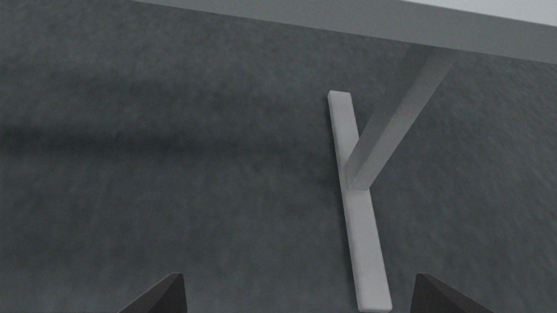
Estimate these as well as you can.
the spot at <426, 7> lateral side relative to the gripper:
right
TCP to the spot at <426, 7> along tool axis:
5.8 in
jaw alignment to the spot at <502, 18>:
4.7 in to the right, 2.2 in up
fingertips to the spot at <388, 0>:
2.1 in to the right, 2.6 in up, 5.7 in forward
